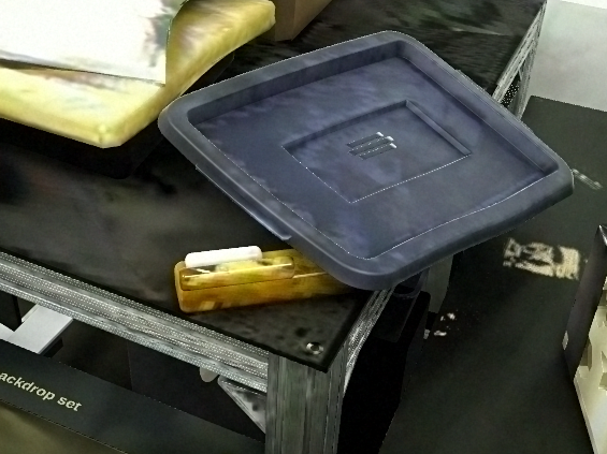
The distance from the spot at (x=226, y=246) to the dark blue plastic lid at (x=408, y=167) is 7.7 in.
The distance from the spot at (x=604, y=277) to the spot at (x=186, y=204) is 14.8 in.
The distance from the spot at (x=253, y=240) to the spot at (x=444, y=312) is 7.8 in.
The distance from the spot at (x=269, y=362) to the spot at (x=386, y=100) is 13.3 in.
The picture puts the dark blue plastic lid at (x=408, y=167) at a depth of 35.8 in.
